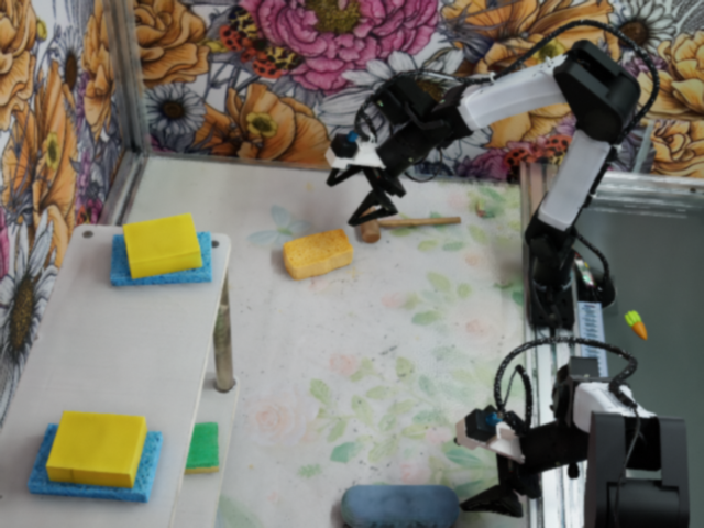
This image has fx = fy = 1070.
need distance the blue cleaning sponge @ x=193, y=275 to the orange cleaning sponge @ x=337, y=250
Give it in metres. Format: JSON

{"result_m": 0.53}

Estimate the yellow rectangular block @ x=79, y=432's real width, not how big it looks in the image. Give it in metres. Format: JSON

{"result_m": 0.09}

Can the hand, opened 0.16 m, get around the orange cleaning sponge @ x=337, y=250? Format: JSON

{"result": true}

How much length does the orange cleaning sponge @ x=337, y=250 have? Give it in metres. Format: JSON

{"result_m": 0.11}

